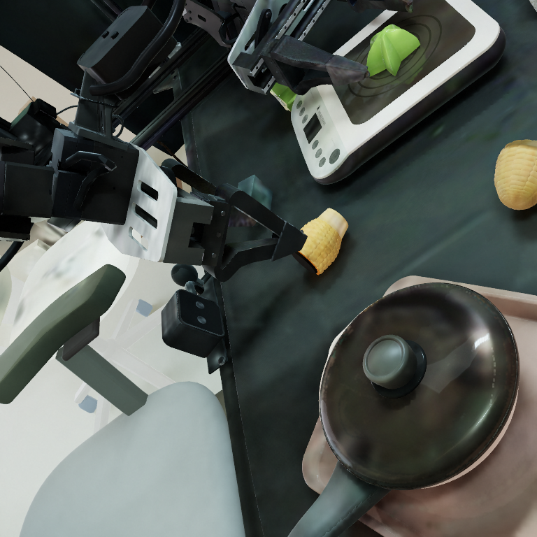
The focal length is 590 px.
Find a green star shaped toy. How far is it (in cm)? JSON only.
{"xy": [388, 44], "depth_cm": 47.9}
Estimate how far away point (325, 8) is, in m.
0.548
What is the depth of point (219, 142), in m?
0.711
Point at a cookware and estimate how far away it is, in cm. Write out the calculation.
Location: (433, 366)
Edges: (341, 464), (497, 308)
Apparent size = sqrt((497 - 341)**2 + (464 - 308)**2) = 221 px
Actual size ~ 11.3 cm
Depth = focal length * actual size / apparent size = 590 * 11.3 / 221 = 30.2 cm
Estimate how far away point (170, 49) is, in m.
0.333
